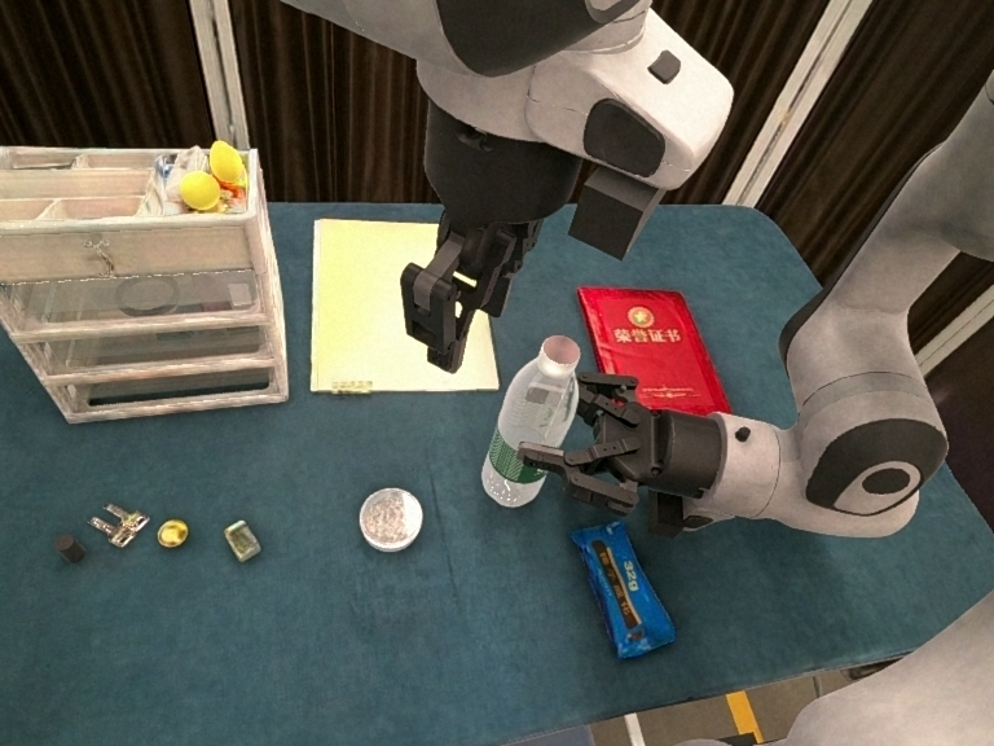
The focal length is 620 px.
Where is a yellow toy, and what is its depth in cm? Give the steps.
Location: (228, 165)
Edge pixels: (225, 142), (225, 182)
Size in pixels = 182 − 142 = 40 px
Actual size ≈ 3.5 cm
Distance = focal length × actual size ÷ size in pixels = 620 × 3.5 ÷ 40 = 54.2 cm
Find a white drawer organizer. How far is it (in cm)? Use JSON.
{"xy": [105, 248], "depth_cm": 48.0}
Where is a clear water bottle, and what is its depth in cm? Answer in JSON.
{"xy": [532, 421], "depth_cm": 50.6}
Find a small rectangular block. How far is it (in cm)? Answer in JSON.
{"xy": [240, 545], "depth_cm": 55.1}
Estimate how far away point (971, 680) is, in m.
0.193
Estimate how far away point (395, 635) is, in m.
0.544
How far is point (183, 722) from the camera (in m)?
0.481
